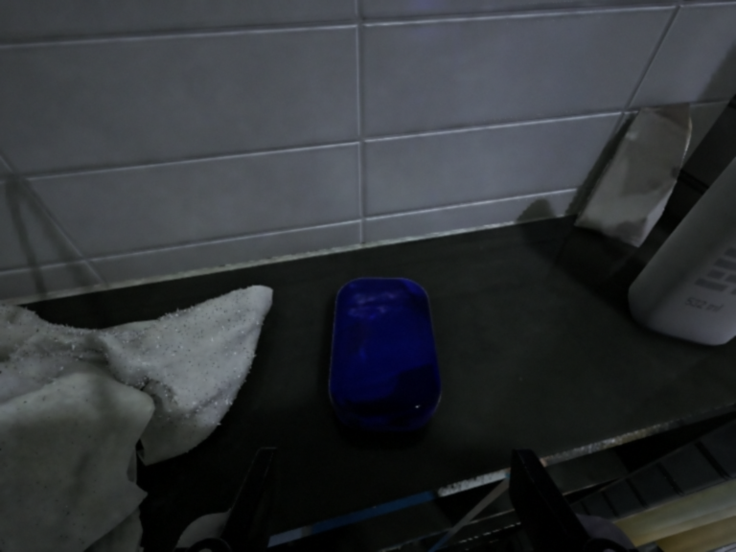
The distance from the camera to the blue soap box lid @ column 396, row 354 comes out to 9.1 inches.
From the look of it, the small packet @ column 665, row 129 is 11.7 inches from the camera.
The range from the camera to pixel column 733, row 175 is 8.4 inches.
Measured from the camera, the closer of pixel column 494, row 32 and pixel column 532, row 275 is pixel column 494, row 32.
